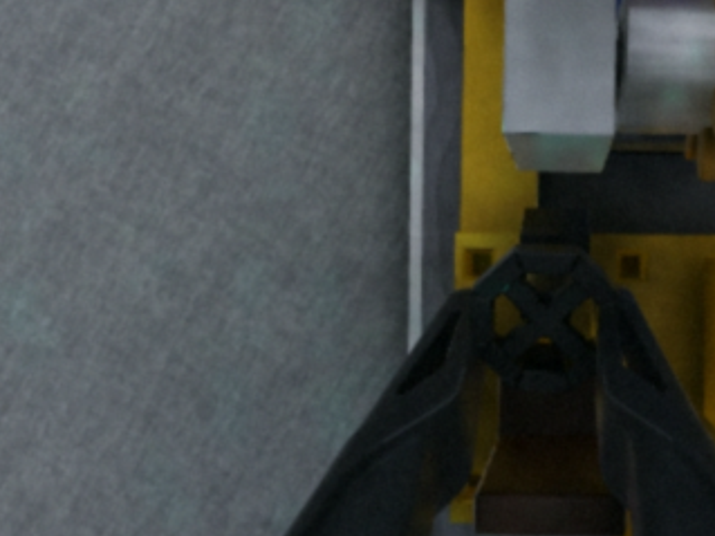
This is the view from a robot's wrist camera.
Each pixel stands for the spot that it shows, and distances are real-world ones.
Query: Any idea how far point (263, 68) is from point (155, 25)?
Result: 0.031 m
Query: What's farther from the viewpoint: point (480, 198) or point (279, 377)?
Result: point (279, 377)
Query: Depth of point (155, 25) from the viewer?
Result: 0.184 m
